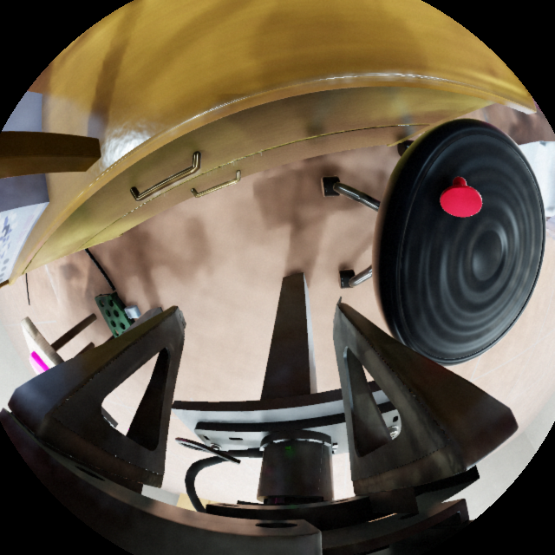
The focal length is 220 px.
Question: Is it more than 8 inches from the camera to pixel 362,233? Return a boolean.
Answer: True

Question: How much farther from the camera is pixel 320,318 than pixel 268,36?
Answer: 19.3 inches.

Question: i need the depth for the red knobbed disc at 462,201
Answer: 5.0 inches.

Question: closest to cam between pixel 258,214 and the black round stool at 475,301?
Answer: The black round stool at 475,301.

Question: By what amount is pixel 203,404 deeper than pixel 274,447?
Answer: 1.3 inches.

